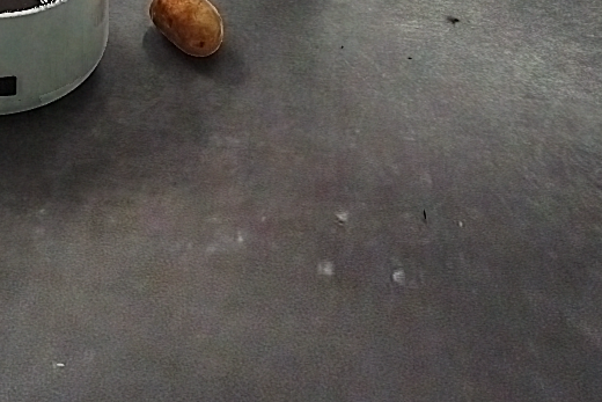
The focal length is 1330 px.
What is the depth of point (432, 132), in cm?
132.3
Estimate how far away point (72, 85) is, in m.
1.289
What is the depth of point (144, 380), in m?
1.047
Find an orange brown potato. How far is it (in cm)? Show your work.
Location: (195, 28)
Opposite edges: (169, 40), (206, 0)
Apparent size = sqrt((206 - 169)^2 + (40 - 0)^2) = 54 px
Actual size ≈ 5.6 cm
Depth = focal length * actual size / apparent size = 1330 * 5.6 / 54 = 137.9 cm
